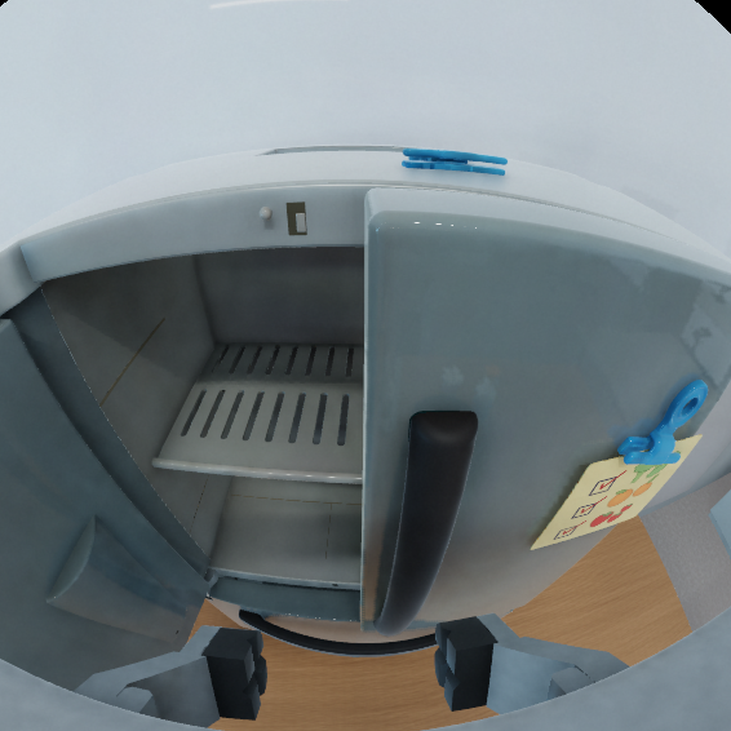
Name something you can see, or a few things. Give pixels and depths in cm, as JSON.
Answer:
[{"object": "yellow checklist note", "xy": [611, 497], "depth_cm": 14.5}, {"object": "blue clip magnet", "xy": [448, 155], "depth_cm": 13.7}]

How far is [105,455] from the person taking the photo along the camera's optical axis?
19.1 centimetres

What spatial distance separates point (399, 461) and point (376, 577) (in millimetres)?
116

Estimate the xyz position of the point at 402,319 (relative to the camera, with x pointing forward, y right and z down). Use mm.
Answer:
(84, 9, -11)

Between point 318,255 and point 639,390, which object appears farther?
point 318,255

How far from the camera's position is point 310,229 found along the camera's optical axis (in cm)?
11.7

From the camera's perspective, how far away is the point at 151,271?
245 millimetres

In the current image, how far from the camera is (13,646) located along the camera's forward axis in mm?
82

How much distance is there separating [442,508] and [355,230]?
94mm

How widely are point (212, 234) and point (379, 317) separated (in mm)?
75

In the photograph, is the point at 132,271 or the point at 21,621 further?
the point at 132,271

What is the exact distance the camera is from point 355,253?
314mm

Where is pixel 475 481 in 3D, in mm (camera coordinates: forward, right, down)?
(127, 42, 42)

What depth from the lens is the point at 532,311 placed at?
84 mm

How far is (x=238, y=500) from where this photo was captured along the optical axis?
0.402 m

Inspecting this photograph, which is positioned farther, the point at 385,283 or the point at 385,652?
the point at 385,652

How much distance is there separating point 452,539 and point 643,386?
0.110 meters

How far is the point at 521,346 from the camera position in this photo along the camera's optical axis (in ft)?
0.296
